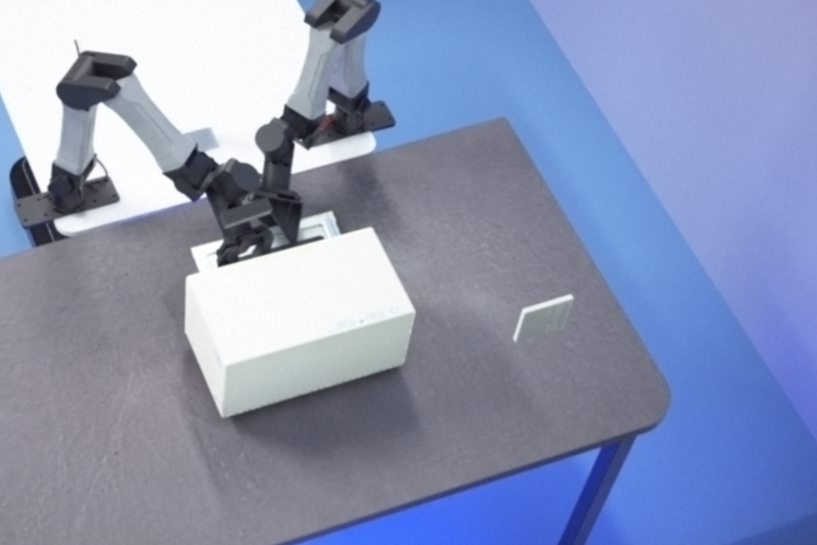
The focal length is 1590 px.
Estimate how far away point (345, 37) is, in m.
2.930
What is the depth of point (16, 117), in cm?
322.9
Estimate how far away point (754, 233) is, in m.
3.932
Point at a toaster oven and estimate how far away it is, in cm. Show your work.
Location: (271, 331)
Edges: (189, 339), (397, 277)
Apparent span = √((397 − 189)² + (339 − 277)²) = 217 px
Real span ≈ 39.4 cm
Distance from the camera = focal length × real span ÷ apparent span = 1590 × 39.4 ÷ 217 = 288.7 cm
